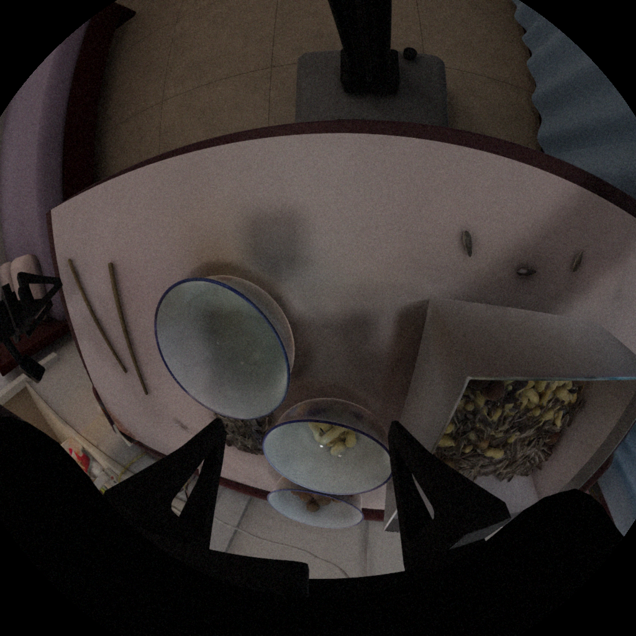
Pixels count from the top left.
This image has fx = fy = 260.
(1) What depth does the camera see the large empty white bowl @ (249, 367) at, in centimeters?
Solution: 26.5 centimeters or so.
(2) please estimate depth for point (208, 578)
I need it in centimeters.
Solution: Approximately 0.9 centimeters.
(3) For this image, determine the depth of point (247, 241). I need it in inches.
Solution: Around 9.0 inches.
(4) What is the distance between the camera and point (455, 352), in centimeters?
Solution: Maybe 13.4 centimeters.
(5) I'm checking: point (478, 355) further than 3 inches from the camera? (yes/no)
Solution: Yes.
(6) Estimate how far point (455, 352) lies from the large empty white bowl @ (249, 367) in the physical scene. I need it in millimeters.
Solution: approx 203 millimeters
